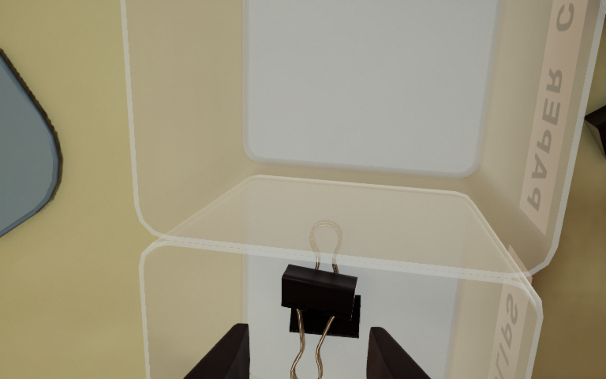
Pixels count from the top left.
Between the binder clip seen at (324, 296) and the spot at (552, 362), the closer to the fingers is the binder clip seen at (324, 296).
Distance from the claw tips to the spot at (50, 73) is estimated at 10.7 cm.
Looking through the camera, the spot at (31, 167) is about 14.9 cm away.
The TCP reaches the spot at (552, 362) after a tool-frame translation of 7.0 cm to the right, 2.1 cm down and 1.7 cm forward.
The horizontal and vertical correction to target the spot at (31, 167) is 8.6 cm to the left and 2.5 cm up.
